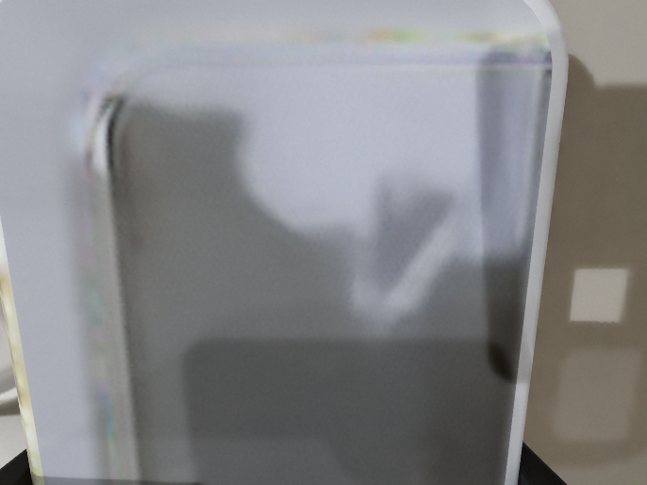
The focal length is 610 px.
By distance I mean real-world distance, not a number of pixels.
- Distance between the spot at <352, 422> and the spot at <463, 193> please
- My estimate is 35 mm.
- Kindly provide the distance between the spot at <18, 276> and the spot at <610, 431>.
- My estimate is 170 mm.
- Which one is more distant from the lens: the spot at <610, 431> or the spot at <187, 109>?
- The spot at <610, 431> is the more distant one.
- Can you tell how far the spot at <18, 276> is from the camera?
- The depth is 78 mm.
